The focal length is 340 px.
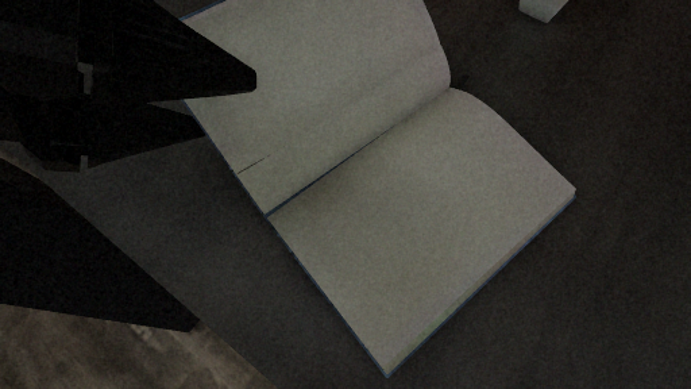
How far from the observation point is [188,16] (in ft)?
0.760

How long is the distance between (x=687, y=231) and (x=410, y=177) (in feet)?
0.744

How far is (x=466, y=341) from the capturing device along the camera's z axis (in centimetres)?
24.6

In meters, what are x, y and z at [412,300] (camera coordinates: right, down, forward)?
(0.049, 0.077, 0.249)

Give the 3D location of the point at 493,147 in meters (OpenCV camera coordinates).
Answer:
(0.126, -0.040, 0.290)

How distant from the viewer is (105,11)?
0.114 meters

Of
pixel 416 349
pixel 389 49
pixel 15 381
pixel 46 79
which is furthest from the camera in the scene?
pixel 15 381

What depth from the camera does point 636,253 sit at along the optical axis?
27.0cm

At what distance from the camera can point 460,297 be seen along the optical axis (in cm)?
25.2

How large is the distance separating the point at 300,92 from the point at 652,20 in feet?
1.350

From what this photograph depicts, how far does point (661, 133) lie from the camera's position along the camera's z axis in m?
0.317

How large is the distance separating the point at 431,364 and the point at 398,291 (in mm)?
54

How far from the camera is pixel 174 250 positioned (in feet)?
0.925

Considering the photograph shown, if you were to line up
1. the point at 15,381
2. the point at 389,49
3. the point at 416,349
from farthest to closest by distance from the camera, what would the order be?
the point at 15,381 > the point at 389,49 > the point at 416,349

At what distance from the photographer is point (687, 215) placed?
28.2 centimetres

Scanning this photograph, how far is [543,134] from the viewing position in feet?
1.051

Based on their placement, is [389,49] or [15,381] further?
[15,381]

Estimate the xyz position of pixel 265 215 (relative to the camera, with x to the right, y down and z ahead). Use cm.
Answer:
(-6.7, 1.7, 28.6)

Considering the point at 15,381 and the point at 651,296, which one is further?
the point at 15,381

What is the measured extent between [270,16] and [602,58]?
13.50 inches

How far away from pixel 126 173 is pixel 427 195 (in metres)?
0.272

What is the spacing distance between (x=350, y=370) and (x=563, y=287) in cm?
17.2
